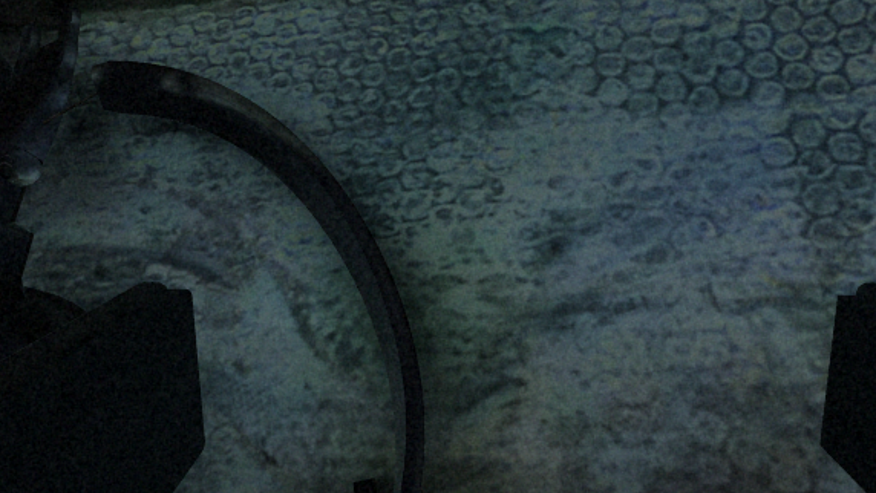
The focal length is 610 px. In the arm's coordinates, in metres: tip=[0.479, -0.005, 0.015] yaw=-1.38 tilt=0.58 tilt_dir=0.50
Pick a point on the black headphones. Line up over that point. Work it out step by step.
Black headphones: at (37, 103)
Spot straight below the gripper: (560, 402)
Gap right in the picture ~ -0.169 m
Gap up in the picture ~ 0.096 m
Picture right, in the arm's axes = (cos(yaw), sin(yaw)) = (cos(-1.38), sin(-1.38)) = (0.190, -0.982)
Picture up, in the arm's axes = (-sin(yaw), cos(yaw)) = (0.982, 0.190)
Move = gap right * picture right + gap up * picture up = -0.169 * (0.190, -0.982) + 0.096 * (0.982, 0.190) = (0.062, 0.184) m
Target = tip + move = (0.479, -0.005) + (0.062, 0.184) = (0.541, 0.179) m
Distance to move = sqrt(0.062**2 + 0.184**2) = 0.194 m
Lined up already (within 0.02 m)? 0.194 >= 0.02, so no
